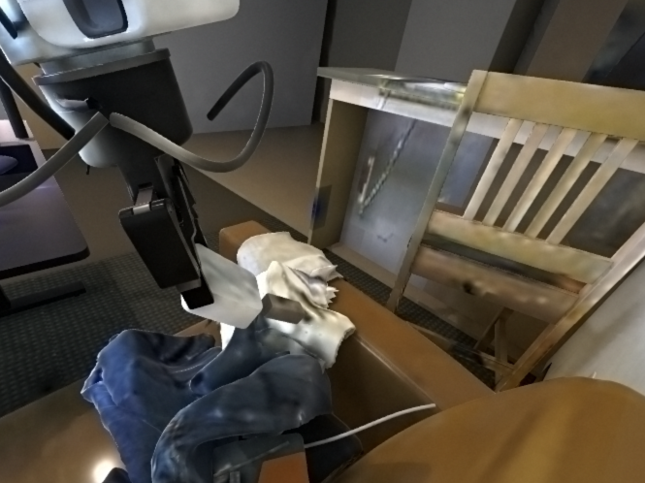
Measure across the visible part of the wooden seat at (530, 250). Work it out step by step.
True size ≈ 75.2 cm
Opposite edges: (487, 368), (593, 84)
Apparent size = √((593 - 487)² + (368 - 84)²) = 303 px
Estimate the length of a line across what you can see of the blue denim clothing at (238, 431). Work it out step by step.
True size ≈ 24.9 cm
Opposite edges: (130, 479), (330, 392)
Apparent size = √((330 - 130)² + (479 - 392)²) = 218 px
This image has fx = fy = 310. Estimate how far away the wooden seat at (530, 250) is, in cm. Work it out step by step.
Distance = focal length · true size / apparent size = 310 · 75.2 / 303 = 76.9 cm
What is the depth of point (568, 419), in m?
0.23
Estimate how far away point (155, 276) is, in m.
0.20
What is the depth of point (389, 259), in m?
1.82
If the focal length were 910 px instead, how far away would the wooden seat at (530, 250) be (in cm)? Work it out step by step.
Distance = focal length · true size / apparent size = 910 · 75.2 / 303 = 225.8 cm
